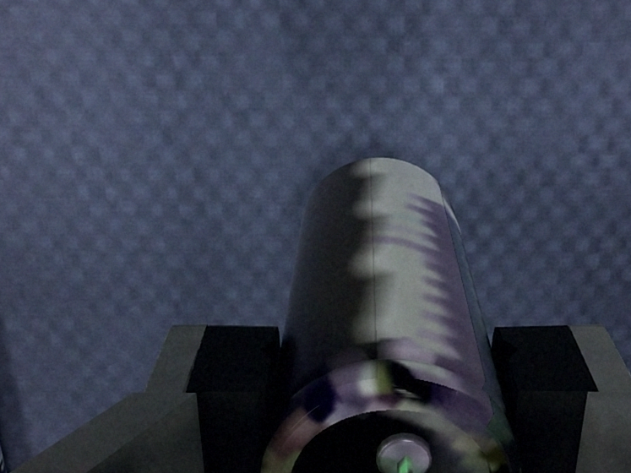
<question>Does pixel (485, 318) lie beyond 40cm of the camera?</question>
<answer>no</answer>
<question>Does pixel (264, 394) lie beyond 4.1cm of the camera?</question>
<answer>yes</answer>
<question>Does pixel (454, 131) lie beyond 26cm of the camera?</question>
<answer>no</answer>
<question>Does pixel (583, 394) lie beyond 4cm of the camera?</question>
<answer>yes</answer>
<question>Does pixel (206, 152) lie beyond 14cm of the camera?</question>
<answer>yes</answer>
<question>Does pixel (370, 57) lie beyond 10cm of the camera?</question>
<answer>yes</answer>
